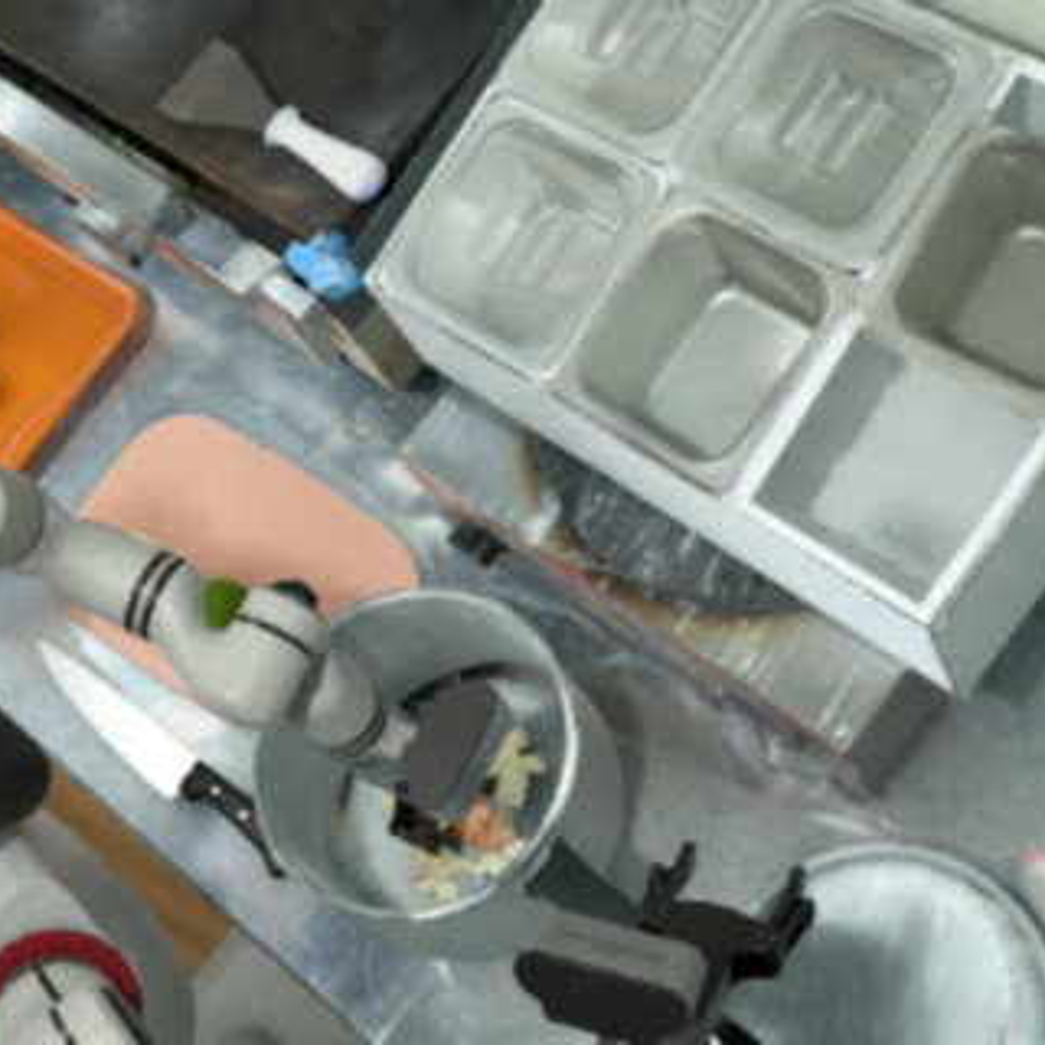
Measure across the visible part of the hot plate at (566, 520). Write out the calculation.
Physical size: about 45.1 cm
Edge pixels: (406, 440), (901, 752)
Apparent size = sqrt((901 - 406)^2 + (752 - 440)^2) = 585 px
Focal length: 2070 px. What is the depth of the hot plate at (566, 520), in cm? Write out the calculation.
Distance from the camera = focal length * physical size / apparent size = 2070 * 45.1 / 585 = 159.6 cm
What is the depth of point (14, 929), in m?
1.27
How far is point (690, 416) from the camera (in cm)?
151.4
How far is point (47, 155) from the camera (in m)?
1.72
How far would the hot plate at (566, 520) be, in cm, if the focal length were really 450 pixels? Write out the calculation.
Distance from the camera = focal length * physical size / apparent size = 450 * 45.1 / 585 = 34.7 cm
